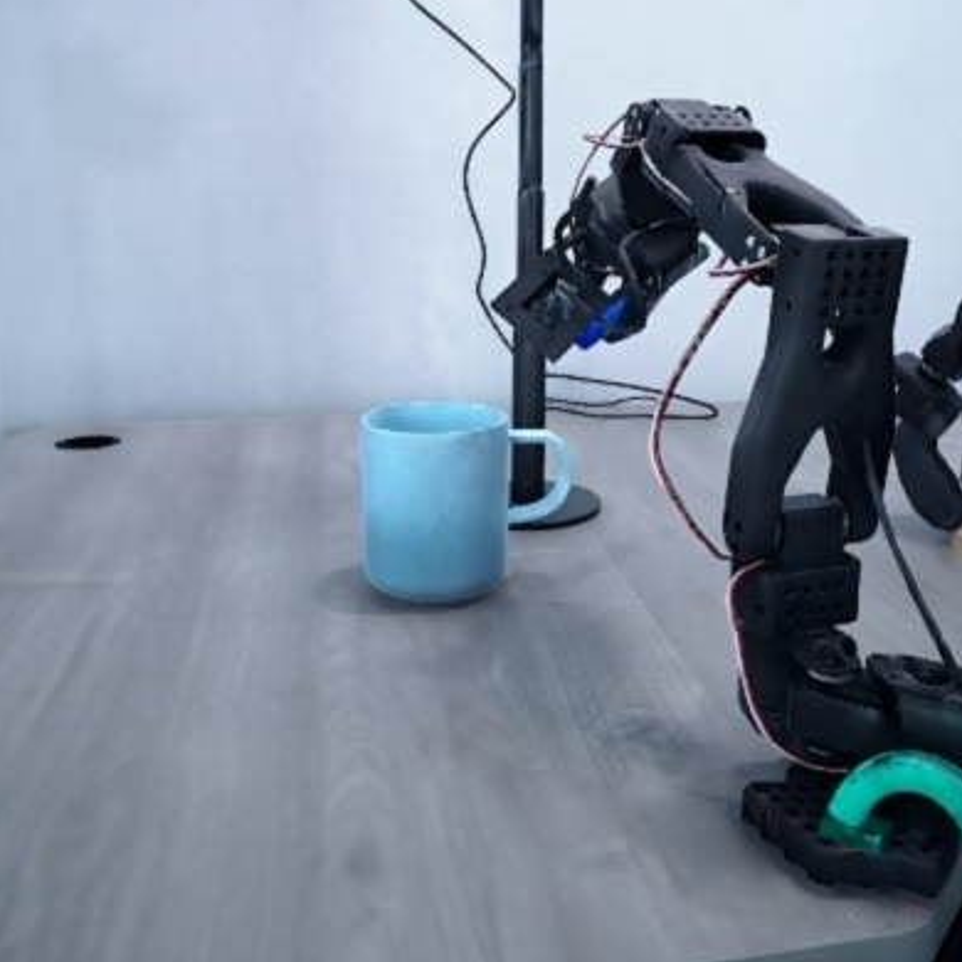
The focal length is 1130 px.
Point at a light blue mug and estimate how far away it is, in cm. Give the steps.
Pixel: (440, 457)
Edge pixels: (363, 501), (561, 501)
Size in pixels = 561 − 363 = 198 px
Real size ≈ 12.8 cm
Depth = focal length × real size ÷ size in pixels = 1130 × 12.8 ÷ 198 = 73.1 cm
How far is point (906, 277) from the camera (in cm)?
137.0
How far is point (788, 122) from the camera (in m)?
1.293
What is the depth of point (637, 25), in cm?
122.9
